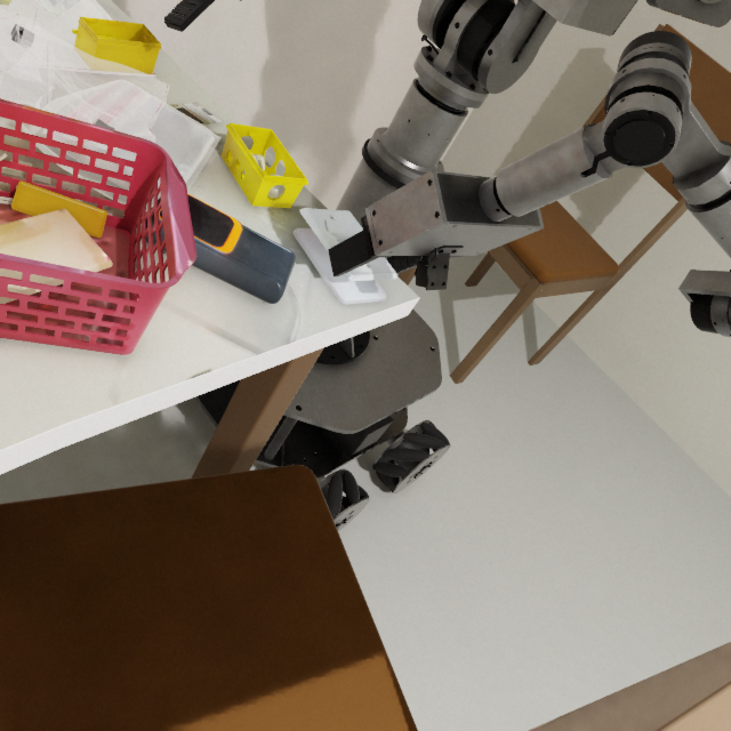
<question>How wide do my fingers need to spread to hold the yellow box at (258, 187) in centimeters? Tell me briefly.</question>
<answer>A gripper closing on the yellow box at (258, 187) needs an opening of about 7.1 cm.</answer>
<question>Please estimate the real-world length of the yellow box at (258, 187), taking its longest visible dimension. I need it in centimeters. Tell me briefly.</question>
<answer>In real life, the yellow box at (258, 187) is about 11.3 cm long.</answer>
